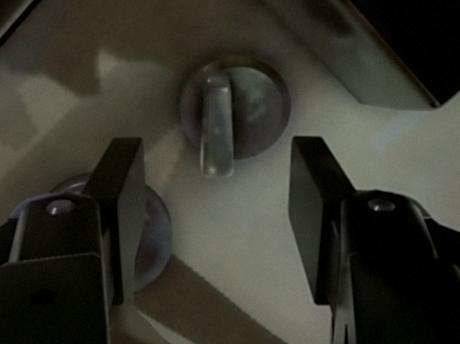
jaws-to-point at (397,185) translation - 2.8 inches right, 1.4 inches down and 2.8 inches forward
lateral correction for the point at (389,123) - right
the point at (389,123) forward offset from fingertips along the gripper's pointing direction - 2.6 inches
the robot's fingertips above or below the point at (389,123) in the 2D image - below
